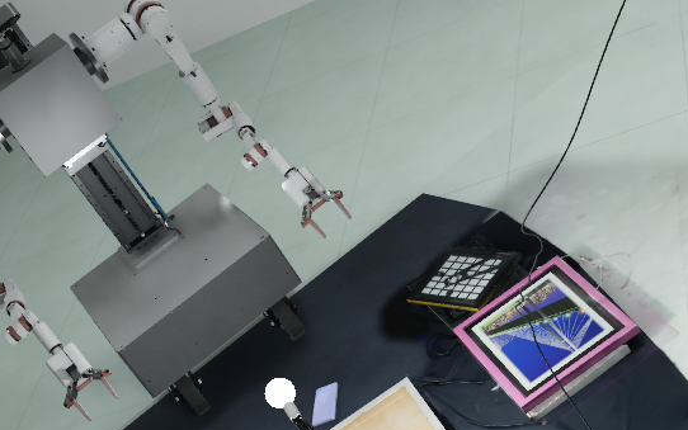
Q: Looking at this photo, would you say the phone at [329, 406] is nearer to the camera than the black tripod stand at [281, 396]? (yes/no)
A: No
Q: Based on this photo, what's the distance between the spot at pixel [546, 141] and the black tripod stand at [281, 396]?
A: 1.72m
Q: Can you estimate how far the spot at pixel [241, 284] is from the phone at [329, 406]?
A: 0.44m
Q: Between the spot at pixel [535, 407] and the spot at pixel [188, 372], what's the distance?
A: 1.16m
Q: Estimate, in the real 3D scene, the distance from the spot at pixel [358, 381] to the spot at pixel [649, 58].
A: 1.49m
Q: I need to know: is the spot at pixel [174, 379] nearer the camera than the spot at pixel [535, 407] is? (yes/no)
A: No
Q: What depth would a depth sensor at the camera report for the spot at pixel [546, 141]?
A: 4.52m
